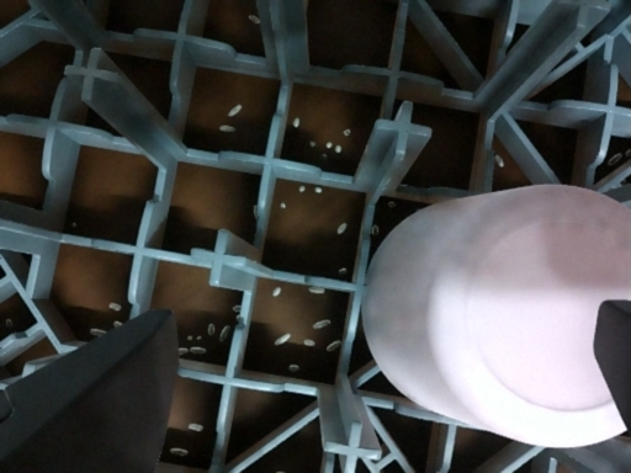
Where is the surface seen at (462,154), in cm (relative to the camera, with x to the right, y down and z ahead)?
(5.6, -3.1, 24.6)

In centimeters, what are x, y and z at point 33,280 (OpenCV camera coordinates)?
(-9.8, 1.5, 22.4)

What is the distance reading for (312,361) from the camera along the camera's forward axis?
239mm

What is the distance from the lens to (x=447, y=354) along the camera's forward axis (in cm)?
13.8

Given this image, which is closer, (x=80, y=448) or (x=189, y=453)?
(x=80, y=448)

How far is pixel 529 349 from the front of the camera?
13.6cm

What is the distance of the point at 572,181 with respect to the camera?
0.786ft

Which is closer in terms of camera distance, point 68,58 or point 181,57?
point 181,57

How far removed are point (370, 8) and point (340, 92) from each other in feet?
0.12

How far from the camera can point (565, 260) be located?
138 millimetres

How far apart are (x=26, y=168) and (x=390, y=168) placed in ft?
0.50

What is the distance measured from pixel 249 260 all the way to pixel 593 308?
0.08 meters

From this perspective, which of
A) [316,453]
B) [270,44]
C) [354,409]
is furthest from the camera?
[316,453]

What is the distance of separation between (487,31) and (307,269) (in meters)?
0.12

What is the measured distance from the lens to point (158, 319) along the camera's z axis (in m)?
0.10

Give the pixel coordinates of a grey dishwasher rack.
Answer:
(43, 24)

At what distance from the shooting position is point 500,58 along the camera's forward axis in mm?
230

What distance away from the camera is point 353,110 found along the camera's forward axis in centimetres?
24.8
